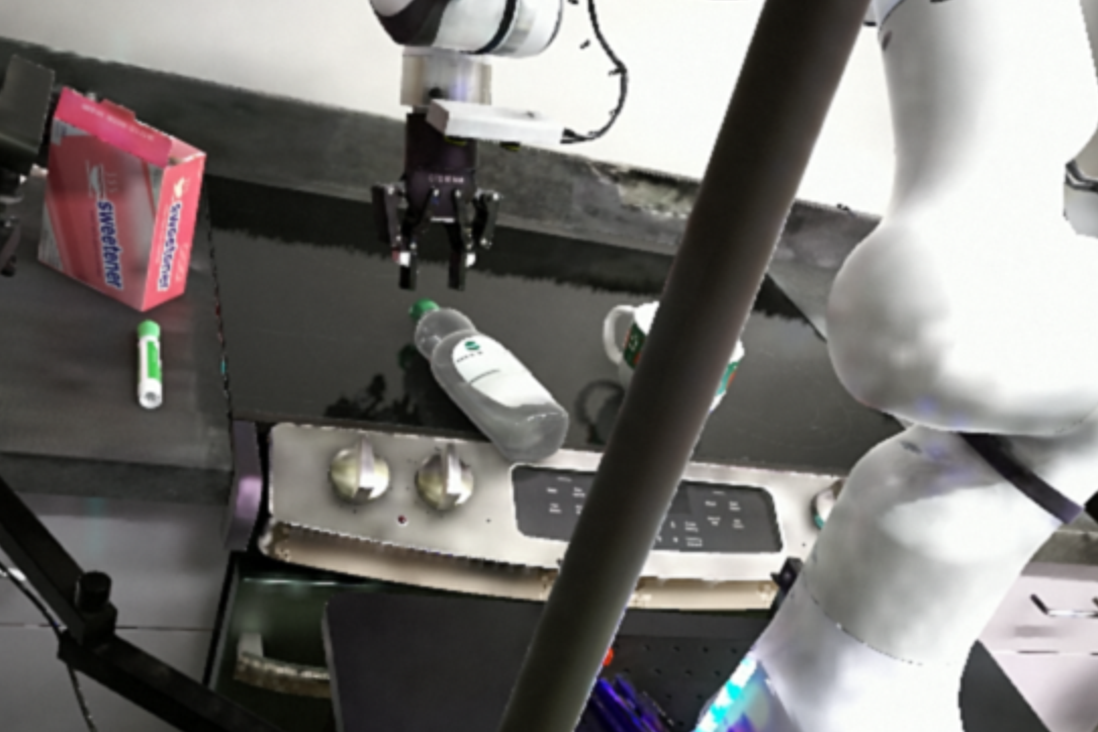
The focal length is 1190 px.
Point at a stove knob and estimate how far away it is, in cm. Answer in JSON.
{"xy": [367, 484], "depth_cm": 99.5}
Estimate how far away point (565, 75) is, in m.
1.566
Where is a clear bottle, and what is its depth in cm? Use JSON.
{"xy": [468, 360], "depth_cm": 113.0}
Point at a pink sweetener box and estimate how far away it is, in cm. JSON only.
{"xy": [118, 247], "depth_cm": 110.9}
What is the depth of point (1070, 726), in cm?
160.2
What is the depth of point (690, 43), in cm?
159.1
